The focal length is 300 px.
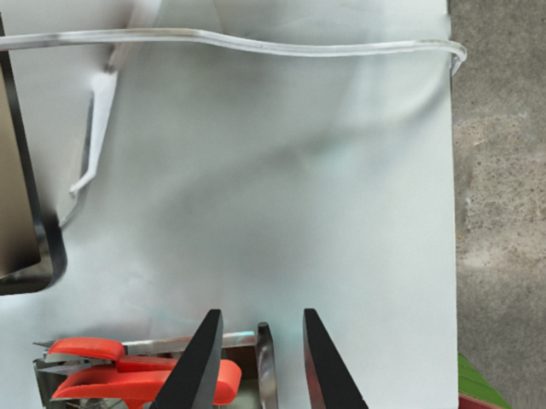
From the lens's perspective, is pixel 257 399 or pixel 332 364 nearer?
pixel 332 364

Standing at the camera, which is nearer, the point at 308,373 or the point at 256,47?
the point at 308,373

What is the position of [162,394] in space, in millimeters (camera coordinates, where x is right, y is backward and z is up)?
(-30, -84, -52)

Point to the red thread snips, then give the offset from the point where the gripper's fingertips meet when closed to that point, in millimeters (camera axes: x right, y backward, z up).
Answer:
(128,385), offset (-72, -44, -53)

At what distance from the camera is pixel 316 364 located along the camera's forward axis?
3.60 inches

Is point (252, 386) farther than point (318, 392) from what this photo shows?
Yes

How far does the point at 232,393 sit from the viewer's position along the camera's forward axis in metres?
0.155

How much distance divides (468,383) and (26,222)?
2.067 feet

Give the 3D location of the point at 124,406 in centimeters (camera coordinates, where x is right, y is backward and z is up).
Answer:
(-9.6, -19.6, -13.0)

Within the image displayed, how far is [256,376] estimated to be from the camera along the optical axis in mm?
217

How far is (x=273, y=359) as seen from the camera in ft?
0.552

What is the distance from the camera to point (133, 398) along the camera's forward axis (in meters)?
0.163

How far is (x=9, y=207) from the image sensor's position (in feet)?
0.497

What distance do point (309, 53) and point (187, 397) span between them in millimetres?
134

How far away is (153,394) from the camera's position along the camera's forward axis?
16.1cm

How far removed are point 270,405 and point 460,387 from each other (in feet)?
1.507

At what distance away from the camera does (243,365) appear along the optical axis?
0.709 feet
